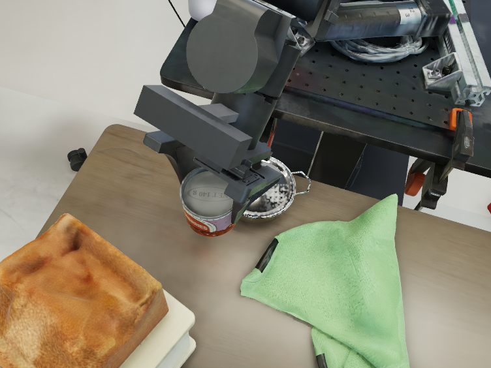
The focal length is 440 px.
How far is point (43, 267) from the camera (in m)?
0.332
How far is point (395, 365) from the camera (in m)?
0.480
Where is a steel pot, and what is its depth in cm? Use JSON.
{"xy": [250, 220], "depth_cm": 56.9}
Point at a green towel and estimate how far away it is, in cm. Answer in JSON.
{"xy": [354, 276], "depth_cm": 53.3}
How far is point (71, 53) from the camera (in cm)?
166.4
